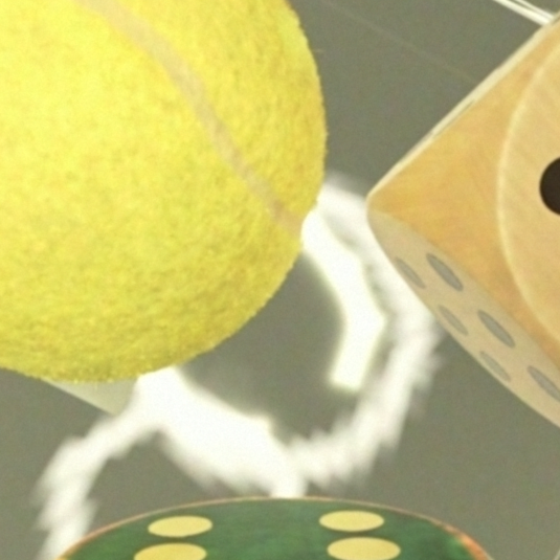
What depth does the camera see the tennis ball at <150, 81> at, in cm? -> about 7.4 cm
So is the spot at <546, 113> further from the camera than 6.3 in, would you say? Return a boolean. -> false
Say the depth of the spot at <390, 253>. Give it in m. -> about 0.124 m
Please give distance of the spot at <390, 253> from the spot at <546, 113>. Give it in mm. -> about 41 mm
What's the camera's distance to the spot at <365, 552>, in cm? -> about 7.8 cm
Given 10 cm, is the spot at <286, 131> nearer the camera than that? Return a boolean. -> true
